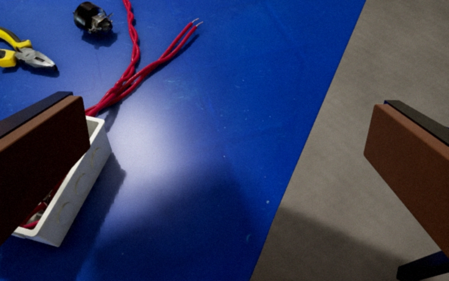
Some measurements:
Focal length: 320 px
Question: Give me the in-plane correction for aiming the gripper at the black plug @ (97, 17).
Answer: left by 16.9 centimetres / up by 0.4 centimetres

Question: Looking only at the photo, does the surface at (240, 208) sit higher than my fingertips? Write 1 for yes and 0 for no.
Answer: 0

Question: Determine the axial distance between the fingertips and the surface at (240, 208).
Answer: 16.1 centimetres

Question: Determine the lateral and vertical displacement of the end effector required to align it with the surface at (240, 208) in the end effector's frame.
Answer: right by 1.1 centimetres / down by 14.6 centimetres

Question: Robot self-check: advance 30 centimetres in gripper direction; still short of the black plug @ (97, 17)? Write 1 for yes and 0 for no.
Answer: 1

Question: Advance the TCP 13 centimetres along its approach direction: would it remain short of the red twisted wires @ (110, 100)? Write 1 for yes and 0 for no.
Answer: 1

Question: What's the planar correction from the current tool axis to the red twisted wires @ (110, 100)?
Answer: left by 12.9 centimetres / down by 7.3 centimetres

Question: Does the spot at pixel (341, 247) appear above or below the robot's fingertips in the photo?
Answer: below

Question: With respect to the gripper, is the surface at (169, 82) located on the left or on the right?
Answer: left

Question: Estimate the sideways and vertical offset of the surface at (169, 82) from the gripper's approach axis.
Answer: left by 7.2 centimetres / down by 6.4 centimetres

